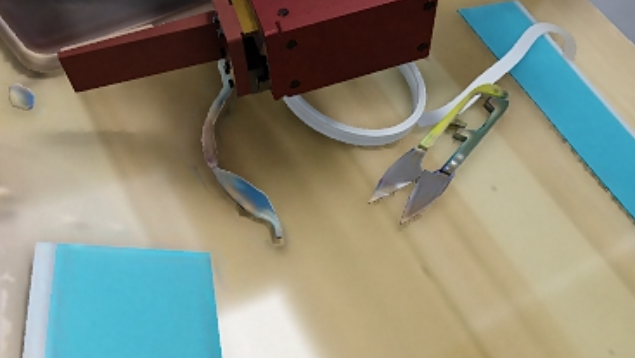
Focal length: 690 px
(1) what is distance between the slender curved scrap seen at (246, 194) and point (156, 282)
[1] 10 centimeters
[2] 18 centimeters
[3] 6 centimeters
Solution: [3]
(2) Which one is closer up, the slender curved scrap seen at (246, 194) or the white tape roll seen at (509, 59)?
[1] the slender curved scrap
[2] the white tape roll
Solution: [1]
(3) Less than 40 centimeters between the lens and point (96, 63)?
[1] Yes
[2] No
Solution: [1]
(4) Is point (156, 282) more than 64 centimeters from where the picture was taken?
[1] Yes
[2] No
Solution: [2]
(5) Give me the range from the camera to point (196, 327).
[1] 77 centimeters
[2] 46 centimeters
[3] 28 centimeters
Solution: [3]
(6) Camera distance of point (40, 357)?
[1] 25 centimeters
[2] 56 centimeters
[3] 37 centimeters
Solution: [1]
